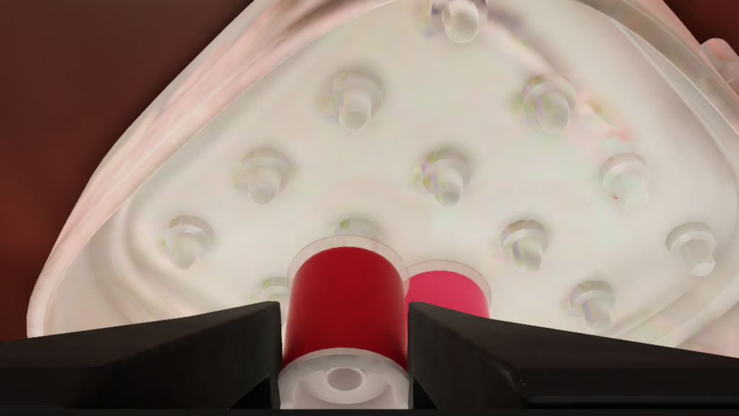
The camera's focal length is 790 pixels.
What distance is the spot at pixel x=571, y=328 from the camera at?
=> roughly 0.171 m
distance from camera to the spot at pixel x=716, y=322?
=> roughly 0.158 m
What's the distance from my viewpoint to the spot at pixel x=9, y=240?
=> roughly 0.159 m
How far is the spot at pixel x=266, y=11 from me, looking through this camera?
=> roughly 0.107 m
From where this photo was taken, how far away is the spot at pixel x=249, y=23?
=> roughly 0.109 m
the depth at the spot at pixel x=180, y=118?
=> roughly 0.104 m
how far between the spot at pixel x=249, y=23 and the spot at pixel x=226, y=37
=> roughly 0.007 m
